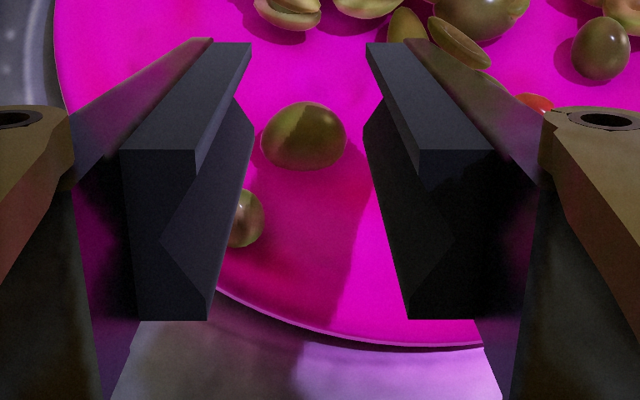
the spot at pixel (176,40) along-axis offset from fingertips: 39 mm
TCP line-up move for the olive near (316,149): right 2 mm, down 14 mm
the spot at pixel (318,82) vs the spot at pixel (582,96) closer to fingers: the spot at pixel (318,82)
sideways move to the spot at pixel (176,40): left 33 mm
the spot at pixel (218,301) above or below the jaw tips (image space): below
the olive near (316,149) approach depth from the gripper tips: 7 mm
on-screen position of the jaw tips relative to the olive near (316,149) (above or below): above
